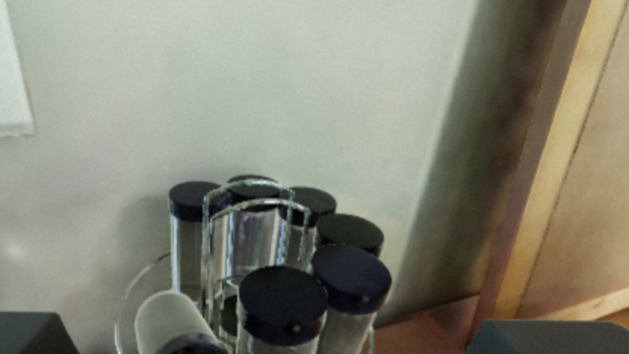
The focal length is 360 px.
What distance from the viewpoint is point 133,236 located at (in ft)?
1.013

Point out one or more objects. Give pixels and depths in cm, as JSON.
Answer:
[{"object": "wire spice rack", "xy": [236, 183], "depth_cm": 21.9}]

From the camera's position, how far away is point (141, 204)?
302 millimetres

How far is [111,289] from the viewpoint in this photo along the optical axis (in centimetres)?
31.6

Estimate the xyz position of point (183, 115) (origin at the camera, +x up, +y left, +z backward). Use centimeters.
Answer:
(5.1, 11.4, -29.4)

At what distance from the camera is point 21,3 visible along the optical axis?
8.51 inches

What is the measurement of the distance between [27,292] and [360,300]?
0.298 m

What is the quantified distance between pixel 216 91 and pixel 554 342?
0.961 feet

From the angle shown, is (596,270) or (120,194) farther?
(596,270)

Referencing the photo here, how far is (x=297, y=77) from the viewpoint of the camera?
0.335 meters

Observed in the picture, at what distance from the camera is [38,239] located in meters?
0.267

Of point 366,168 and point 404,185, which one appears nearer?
point 366,168

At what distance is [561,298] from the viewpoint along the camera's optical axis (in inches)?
19.97

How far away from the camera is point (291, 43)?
12.61 inches

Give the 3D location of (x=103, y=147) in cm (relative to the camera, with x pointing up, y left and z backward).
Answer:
(2.4, 17.4, -27.0)

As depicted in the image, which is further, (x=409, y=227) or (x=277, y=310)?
(x=409, y=227)

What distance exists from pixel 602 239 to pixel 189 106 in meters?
0.515

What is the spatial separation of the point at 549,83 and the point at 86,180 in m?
0.423
